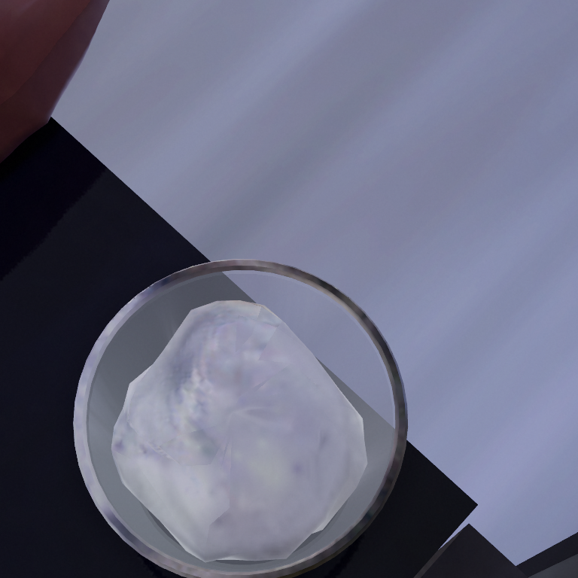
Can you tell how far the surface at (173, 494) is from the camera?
around 294mm
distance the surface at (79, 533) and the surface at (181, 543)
around 42mm
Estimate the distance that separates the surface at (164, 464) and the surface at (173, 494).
around 8mm
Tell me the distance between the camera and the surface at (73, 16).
around 329mm
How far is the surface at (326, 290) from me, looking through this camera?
around 299mm
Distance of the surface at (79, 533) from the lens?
around 325mm
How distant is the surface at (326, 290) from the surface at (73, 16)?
around 111mm
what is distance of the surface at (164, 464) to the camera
around 297mm
